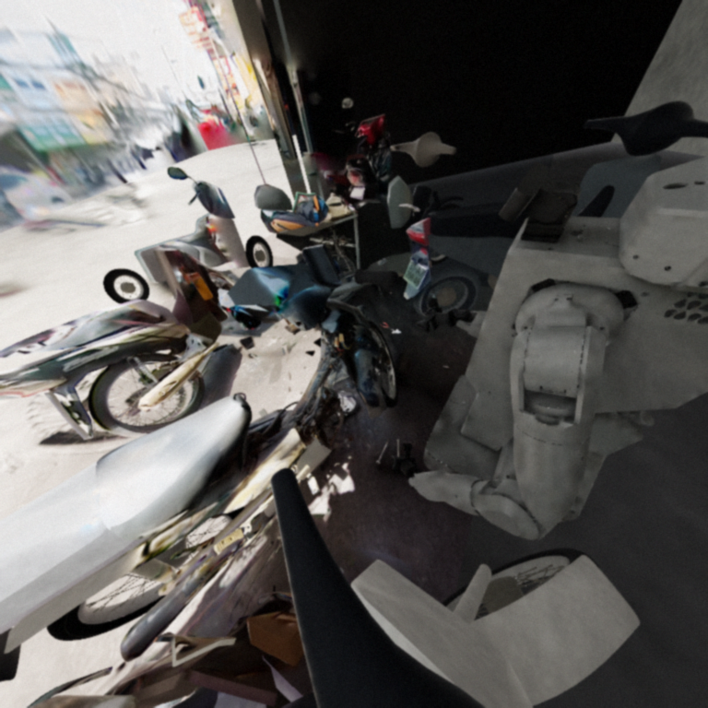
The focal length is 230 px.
**Question:** Distance of the spot at (584, 430) from camera < 300 millimetres?
**Answer:** Nope

**Question:** What distance is the motorcycle at (219, 474) from the camera at in mm?
**Answer:** Approx. 696 millimetres

**Question:** Report the point-to-point distance between the spot at (497, 380) and the motorcycle at (219, 474). [mm]
**Answer:** Approx. 895 millimetres

**Question:** Is the spot at (624, 180) nearer to the camera than the spot at (472, 411), or the other way round?
**Answer:** The spot at (472, 411)

**Question:** Does the spot at (497, 380) lie beyond 300 millimetres of the camera?
**Answer:** Yep

**Question:** Between the spot at (495, 397) and the spot at (458, 442), which is at greater depth?
**Answer:** The spot at (458, 442)

